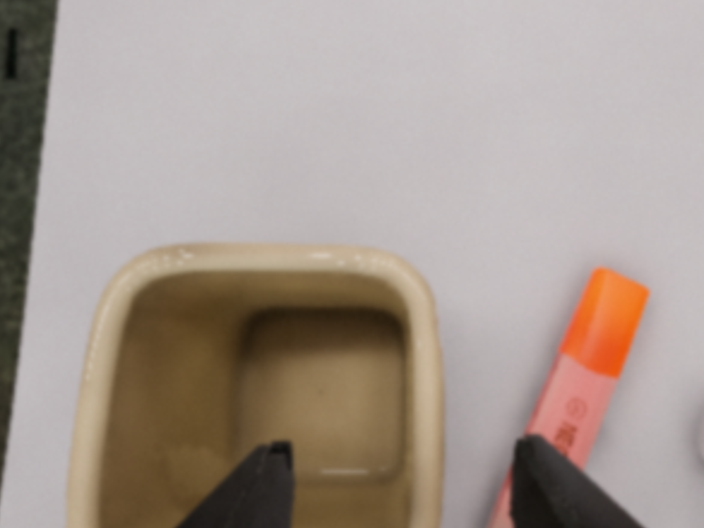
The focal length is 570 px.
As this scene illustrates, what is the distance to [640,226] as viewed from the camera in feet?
0.773

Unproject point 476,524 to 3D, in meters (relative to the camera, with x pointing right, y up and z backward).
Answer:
(0.051, -0.098, -0.227)

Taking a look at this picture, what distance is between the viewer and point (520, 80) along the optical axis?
9.87 inches

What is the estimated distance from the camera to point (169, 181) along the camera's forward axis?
0.260m

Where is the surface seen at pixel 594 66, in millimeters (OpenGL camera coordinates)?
(116, 95, -248)

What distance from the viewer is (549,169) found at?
24.3cm

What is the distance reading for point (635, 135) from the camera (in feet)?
0.792

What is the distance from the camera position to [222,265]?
0.458 feet

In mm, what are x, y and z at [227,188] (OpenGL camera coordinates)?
(-53, 36, -257)

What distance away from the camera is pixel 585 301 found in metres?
0.222

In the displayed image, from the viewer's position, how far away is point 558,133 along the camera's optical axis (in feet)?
0.805

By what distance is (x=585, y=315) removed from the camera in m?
0.220
